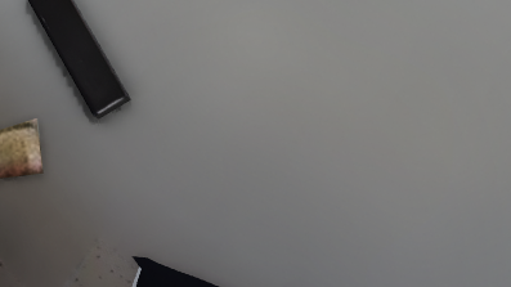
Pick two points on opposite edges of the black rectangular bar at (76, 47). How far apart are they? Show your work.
Real size ≈ 4.2 cm
Edges: (60, 57), (95, 37)
Size in pixels = √((95 - 60)² + (57 - 37)²) = 40 px
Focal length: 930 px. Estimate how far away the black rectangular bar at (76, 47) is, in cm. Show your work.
Depth = focal length · real size / size in pixels = 930 · 4.2 / 40 = 97.7 cm
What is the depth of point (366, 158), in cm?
96.6
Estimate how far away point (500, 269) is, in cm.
93.3
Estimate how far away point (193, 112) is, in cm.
98.7
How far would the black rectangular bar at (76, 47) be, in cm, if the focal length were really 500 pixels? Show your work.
Depth = focal length · real size / size in pixels = 500 · 4.2 / 40 = 52.5 cm
